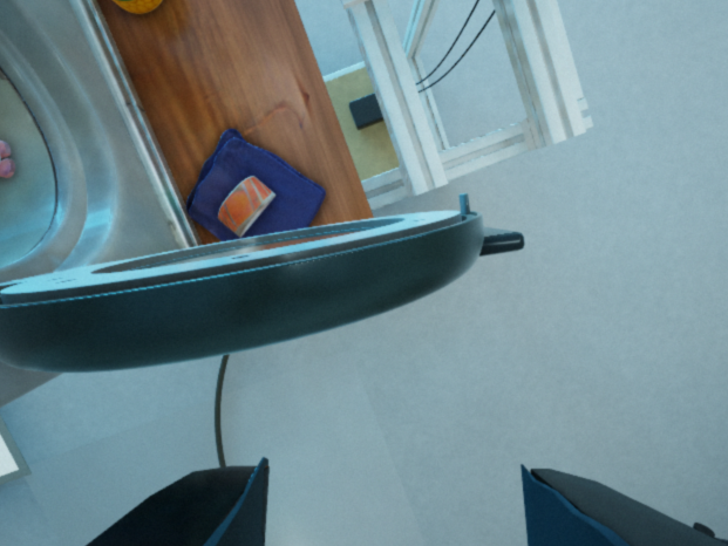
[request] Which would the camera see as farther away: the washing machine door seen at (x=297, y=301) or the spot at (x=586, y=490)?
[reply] washing machine door seen at (x=297, y=301)
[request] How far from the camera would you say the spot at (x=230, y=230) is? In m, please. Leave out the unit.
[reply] 0.421
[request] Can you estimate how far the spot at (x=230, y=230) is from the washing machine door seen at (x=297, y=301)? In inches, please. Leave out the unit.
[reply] 13.8
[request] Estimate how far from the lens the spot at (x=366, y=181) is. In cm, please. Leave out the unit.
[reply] 44.4
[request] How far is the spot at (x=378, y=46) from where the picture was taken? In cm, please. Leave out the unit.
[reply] 36.6
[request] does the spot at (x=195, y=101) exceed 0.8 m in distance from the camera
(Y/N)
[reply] N
